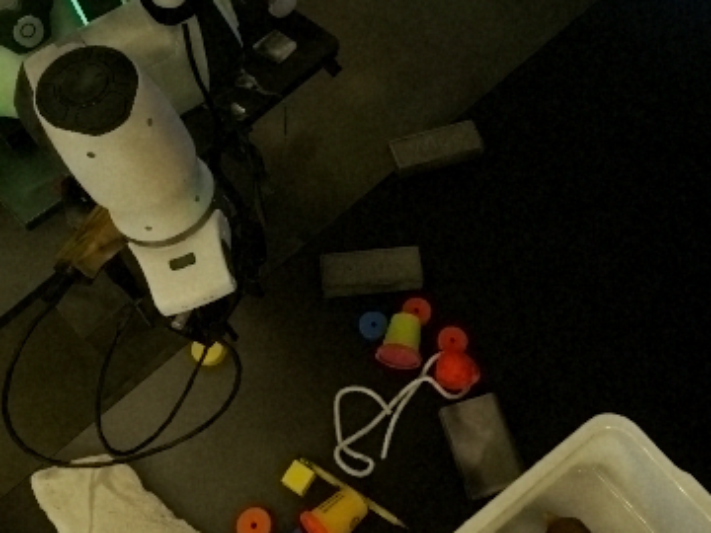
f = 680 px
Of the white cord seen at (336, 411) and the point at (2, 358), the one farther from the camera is the point at (2, 358).
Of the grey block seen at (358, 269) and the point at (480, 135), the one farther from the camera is the point at (480, 135).
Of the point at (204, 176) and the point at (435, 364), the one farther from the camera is the point at (435, 364).
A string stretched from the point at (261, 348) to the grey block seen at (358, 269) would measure 0.151 m.
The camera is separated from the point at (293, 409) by 0.783 m.
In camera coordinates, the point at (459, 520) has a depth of 0.727 m.
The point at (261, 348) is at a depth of 0.817 m.
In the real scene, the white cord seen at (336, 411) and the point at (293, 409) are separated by 0.051 m, point to point.
